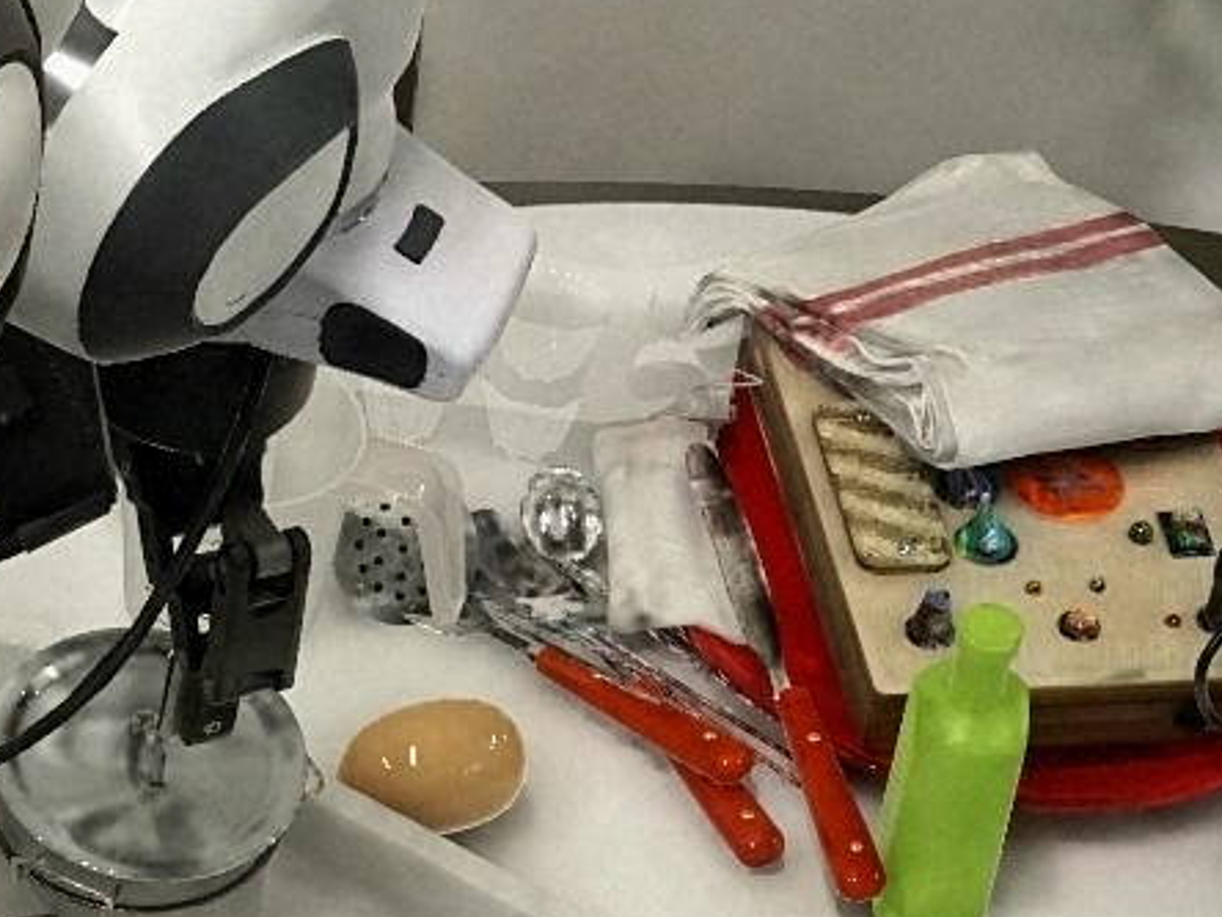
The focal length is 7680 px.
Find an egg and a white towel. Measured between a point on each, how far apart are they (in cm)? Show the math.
Egg: at (430, 747), depth ~ 251.0 cm
White towel: at (989, 359), depth ~ 258.7 cm
Gap across the image ~ 22.7 cm
Depth gap = 258.7 - 251.0 = 7.7 cm
Distance = sqrt(gap across the image**2 + depth gap**2) = sqrt(22.7**2 + 7.7**2) = 24.0 cm
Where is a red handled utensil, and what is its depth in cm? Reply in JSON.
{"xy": [711, 747], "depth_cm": 254.8}
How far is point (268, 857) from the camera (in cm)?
242.0
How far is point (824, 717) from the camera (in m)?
2.580
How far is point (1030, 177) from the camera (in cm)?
275.2
